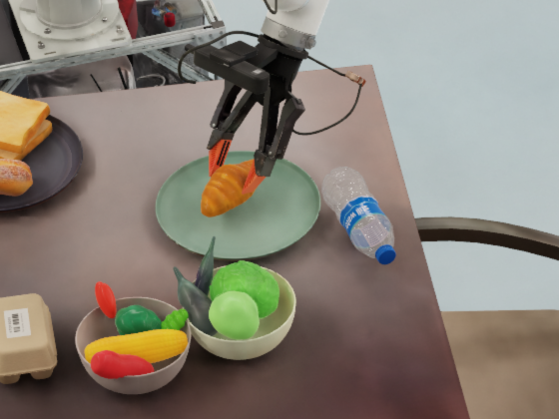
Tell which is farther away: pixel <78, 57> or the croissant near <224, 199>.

My answer is pixel <78, 57>.

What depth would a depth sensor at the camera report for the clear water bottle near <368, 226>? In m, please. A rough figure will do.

Its depth is about 3.7m.

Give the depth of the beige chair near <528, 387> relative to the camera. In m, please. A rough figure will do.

Roughly 3.8m.

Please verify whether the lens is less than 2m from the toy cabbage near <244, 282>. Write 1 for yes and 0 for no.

0

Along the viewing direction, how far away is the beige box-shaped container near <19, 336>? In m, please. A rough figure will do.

It's about 3.5m away.

